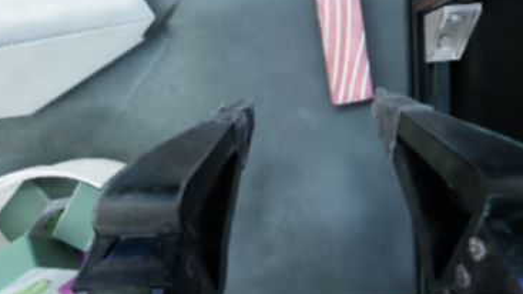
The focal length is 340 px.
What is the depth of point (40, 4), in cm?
15.0
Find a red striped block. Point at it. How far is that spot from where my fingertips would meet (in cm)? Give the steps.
Where the fingertips would meet: pixel (312, 100), depth: about 14.8 cm
Red striped block: pixel (345, 12), depth: about 21.0 cm
Forward = object depth - fingertip depth = 21.0 - 14.8 = 6.2 cm
Right of the fingertips: about 2.3 cm
Down from the fingertips: about -5.9 cm
Total distance = sqrt(forward^2 + right^2 + down^2) = sqrt(6.2^2 + 2.3^2 + (-5.9)^2) = 8.9 cm
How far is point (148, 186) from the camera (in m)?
0.076
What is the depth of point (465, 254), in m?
0.084
